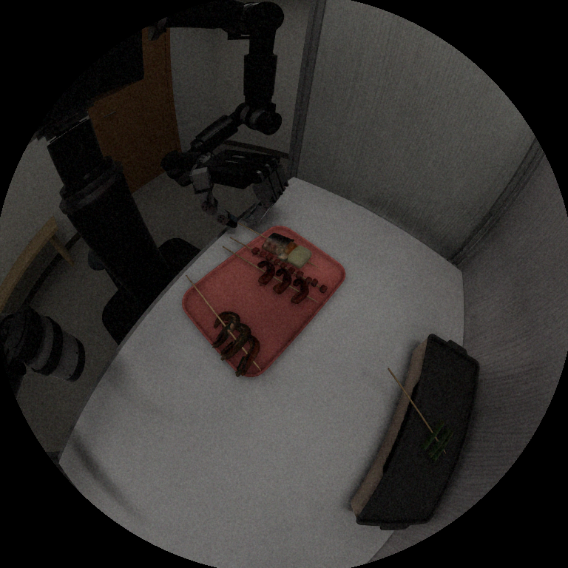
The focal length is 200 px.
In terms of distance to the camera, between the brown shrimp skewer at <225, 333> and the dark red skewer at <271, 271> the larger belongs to the dark red skewer.
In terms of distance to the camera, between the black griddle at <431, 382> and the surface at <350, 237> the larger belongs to the surface at <350, 237>.
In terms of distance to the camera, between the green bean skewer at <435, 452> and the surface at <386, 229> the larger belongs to the surface at <386, 229>.
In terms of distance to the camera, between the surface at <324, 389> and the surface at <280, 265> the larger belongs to the surface at <280, 265>.
